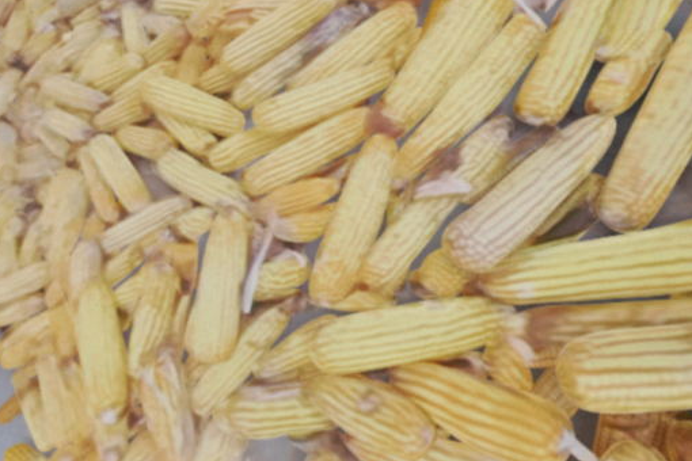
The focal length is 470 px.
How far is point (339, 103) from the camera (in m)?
0.56
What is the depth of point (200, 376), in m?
0.59
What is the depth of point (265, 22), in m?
0.62
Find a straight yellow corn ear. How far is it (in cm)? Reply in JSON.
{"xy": [679, 254], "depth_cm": 34.0}
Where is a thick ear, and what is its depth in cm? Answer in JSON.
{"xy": [611, 361], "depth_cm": 31.5}
